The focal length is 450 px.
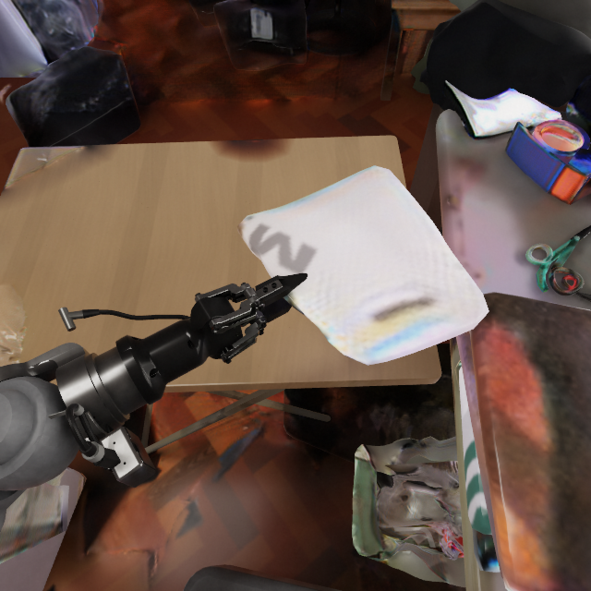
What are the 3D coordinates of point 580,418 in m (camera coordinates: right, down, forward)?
(0.269, 0.117, 0.425)

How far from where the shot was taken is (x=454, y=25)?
0.825 metres

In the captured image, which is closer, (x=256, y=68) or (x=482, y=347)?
(x=482, y=347)

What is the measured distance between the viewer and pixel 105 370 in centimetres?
39.8

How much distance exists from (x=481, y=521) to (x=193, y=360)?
32.5 centimetres

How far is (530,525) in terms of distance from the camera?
38.9 centimetres

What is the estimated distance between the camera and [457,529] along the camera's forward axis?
2.380ft

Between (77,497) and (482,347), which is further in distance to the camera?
(77,497)

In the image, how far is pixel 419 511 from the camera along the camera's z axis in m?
0.746

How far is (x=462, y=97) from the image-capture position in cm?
81.9

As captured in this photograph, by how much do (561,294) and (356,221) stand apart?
1.144 ft

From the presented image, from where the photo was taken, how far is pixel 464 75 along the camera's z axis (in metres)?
0.829

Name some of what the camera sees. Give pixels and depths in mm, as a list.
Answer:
- white packet [369,300]: 447 mm
- green scissors [561,258]: 669 mm
- green waste bin [418,452]: 792 mm
- white cloth [493,110]: 785 mm

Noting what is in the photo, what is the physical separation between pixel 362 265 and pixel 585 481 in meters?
0.281

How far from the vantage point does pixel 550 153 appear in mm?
703

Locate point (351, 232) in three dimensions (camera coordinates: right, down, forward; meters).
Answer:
(0.062, -0.070, 0.497)

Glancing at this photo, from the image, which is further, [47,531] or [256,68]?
[256,68]

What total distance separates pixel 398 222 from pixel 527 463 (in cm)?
26.9
